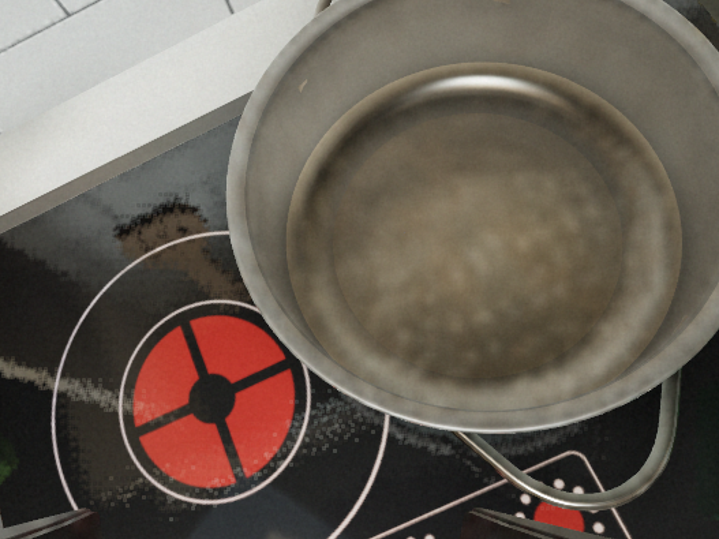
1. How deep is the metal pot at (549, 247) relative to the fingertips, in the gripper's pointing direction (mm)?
Roughly 111 mm.
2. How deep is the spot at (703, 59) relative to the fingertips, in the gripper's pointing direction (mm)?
Roughly 90 mm.
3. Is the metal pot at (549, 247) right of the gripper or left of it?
Right.
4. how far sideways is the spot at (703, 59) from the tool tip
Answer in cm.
Right: 9.8 cm.
